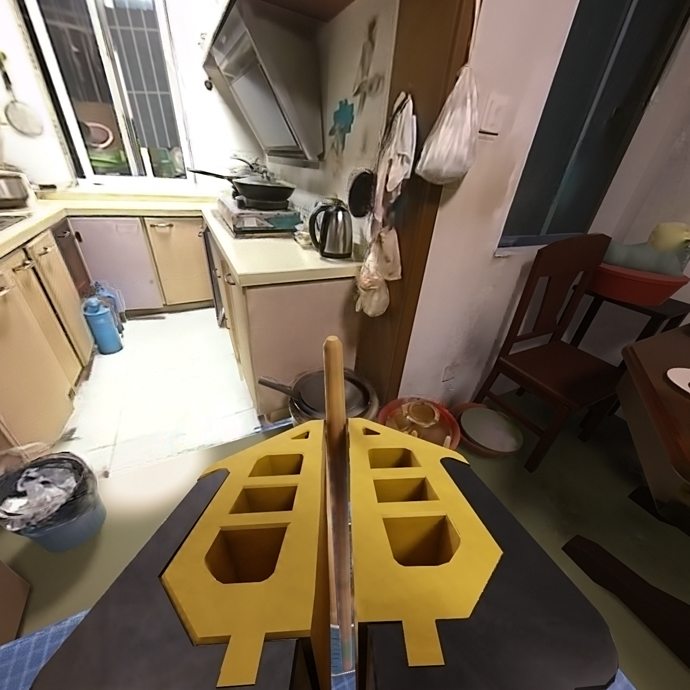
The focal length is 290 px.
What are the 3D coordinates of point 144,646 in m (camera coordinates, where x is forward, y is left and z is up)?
(0.031, 0.021, -0.031)

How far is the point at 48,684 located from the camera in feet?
0.09

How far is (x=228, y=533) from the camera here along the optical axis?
0.155 ft

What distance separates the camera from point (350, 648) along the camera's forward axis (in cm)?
17.6

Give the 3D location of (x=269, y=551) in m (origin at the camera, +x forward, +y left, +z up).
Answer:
(0.050, 0.013, -0.035)

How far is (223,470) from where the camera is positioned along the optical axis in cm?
6.3

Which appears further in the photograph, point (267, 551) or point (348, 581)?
point (348, 581)

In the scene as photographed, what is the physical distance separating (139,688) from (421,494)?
0.05m

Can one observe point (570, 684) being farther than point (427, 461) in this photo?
No

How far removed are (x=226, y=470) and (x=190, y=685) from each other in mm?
38

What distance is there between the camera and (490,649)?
3.0 cm

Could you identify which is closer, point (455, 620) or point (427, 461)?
point (455, 620)

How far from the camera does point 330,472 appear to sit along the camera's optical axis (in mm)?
100

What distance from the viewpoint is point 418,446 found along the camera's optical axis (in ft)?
0.23

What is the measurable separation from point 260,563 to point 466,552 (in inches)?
1.39

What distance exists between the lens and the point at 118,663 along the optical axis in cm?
2.9

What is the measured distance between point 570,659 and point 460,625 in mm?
10
